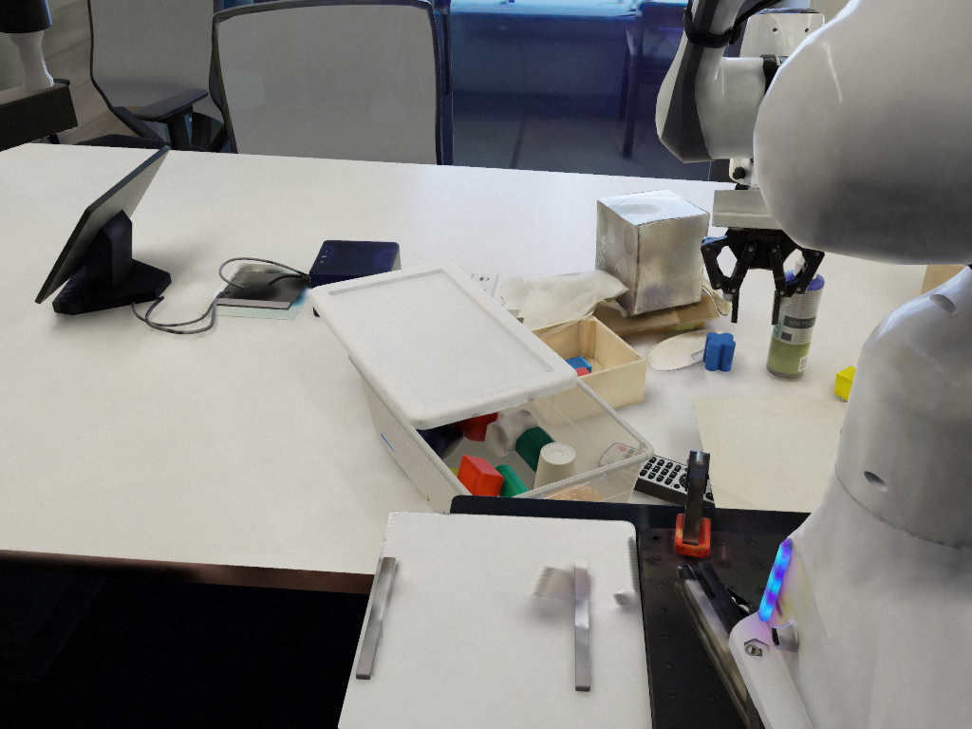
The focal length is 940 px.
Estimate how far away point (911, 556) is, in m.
0.48
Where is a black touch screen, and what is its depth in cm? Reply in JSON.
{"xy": [89, 253], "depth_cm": 138.5}
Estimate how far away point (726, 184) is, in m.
1.83
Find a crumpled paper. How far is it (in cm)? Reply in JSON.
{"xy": [565, 303], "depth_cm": 128.9}
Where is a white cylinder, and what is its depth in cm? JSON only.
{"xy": [519, 422], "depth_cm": 107.9}
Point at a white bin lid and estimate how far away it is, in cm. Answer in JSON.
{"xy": [423, 316], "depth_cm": 113.9}
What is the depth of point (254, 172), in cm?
189.1
